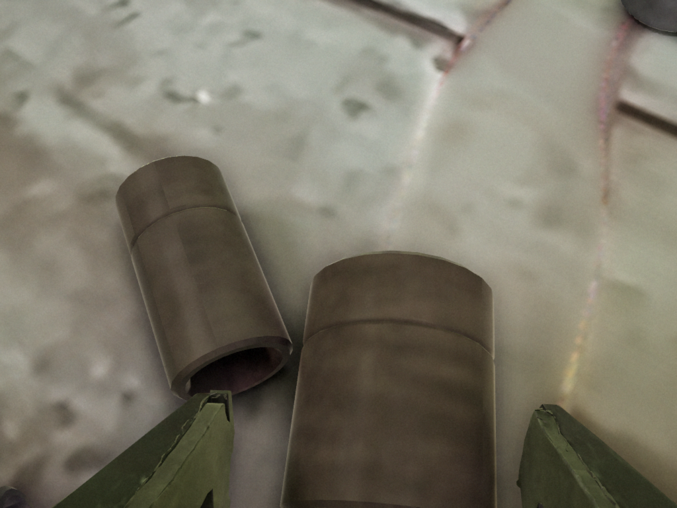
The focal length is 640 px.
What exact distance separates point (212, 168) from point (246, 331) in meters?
0.04

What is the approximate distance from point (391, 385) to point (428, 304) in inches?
0.54

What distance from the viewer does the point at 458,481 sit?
0.278 ft

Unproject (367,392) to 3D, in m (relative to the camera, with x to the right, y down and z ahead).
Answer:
(0.004, 0.019, 0.089)

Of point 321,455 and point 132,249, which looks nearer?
point 321,455

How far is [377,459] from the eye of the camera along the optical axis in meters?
0.08

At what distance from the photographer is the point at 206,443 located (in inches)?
3.25

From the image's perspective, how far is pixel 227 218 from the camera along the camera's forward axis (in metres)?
0.12

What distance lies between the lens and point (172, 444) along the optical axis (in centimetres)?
7.8

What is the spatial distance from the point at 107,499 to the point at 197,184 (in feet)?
0.22

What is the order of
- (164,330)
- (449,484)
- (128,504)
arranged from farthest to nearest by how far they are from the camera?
(164,330), (449,484), (128,504)

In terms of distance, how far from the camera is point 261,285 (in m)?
0.12

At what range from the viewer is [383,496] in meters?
0.08

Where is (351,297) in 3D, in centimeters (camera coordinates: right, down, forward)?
(0.2, 0.7, 9.8)

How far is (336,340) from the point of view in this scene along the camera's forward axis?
0.312ft

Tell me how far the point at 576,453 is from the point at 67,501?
2.22 inches

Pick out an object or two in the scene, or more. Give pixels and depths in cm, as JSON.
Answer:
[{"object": "dark socket", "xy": [204, 250], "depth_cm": 11.2}]

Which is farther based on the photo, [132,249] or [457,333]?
[132,249]
